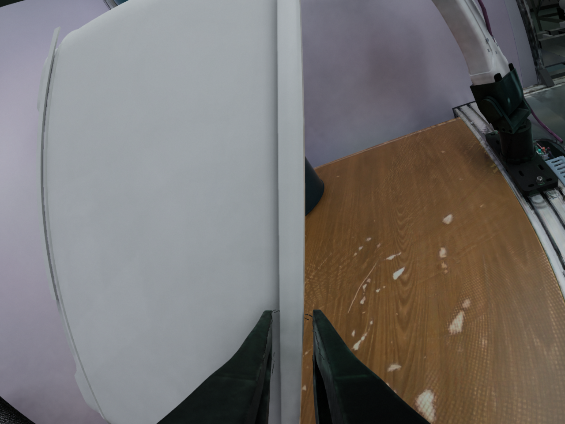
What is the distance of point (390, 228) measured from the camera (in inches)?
17.02

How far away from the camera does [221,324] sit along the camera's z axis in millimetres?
103

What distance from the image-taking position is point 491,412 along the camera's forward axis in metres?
0.154

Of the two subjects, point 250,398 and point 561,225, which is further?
point 561,225

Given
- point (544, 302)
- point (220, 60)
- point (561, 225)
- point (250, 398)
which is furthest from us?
point (561, 225)

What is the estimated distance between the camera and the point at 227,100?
0.093 meters

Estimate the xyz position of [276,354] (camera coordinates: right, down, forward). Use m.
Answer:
(-0.002, 0.057, 0.101)

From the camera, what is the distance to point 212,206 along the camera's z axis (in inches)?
3.87

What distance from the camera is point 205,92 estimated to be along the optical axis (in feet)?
0.309

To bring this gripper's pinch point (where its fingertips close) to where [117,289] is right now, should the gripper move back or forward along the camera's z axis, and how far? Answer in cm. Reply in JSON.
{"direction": "forward", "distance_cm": 1.8}

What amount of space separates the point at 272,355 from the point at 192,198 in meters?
0.069

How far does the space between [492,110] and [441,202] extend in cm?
17.5

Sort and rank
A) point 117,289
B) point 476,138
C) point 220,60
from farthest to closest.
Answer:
point 476,138
point 117,289
point 220,60

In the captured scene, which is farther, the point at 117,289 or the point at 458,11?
the point at 458,11

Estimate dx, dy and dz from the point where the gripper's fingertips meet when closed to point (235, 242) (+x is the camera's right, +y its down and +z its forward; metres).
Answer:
(-0.021, -0.029, 0.004)

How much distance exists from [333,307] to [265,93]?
0.344m

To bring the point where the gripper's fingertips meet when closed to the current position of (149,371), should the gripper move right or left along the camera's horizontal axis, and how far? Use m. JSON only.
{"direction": "left", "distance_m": 0.073}

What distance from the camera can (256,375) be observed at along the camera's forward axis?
54 mm

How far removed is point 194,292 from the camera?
104 mm

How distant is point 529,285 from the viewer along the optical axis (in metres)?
0.219

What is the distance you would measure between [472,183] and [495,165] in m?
0.064

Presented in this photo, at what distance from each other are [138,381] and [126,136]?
0.128 meters

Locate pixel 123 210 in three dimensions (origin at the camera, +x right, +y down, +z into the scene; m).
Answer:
(-0.069, 0.000, 0.106)

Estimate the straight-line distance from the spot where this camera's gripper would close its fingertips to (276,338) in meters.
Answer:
0.013

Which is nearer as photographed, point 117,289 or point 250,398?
point 250,398

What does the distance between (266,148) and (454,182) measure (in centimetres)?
44.9

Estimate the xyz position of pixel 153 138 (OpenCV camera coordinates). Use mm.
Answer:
(-52, -30, 100)
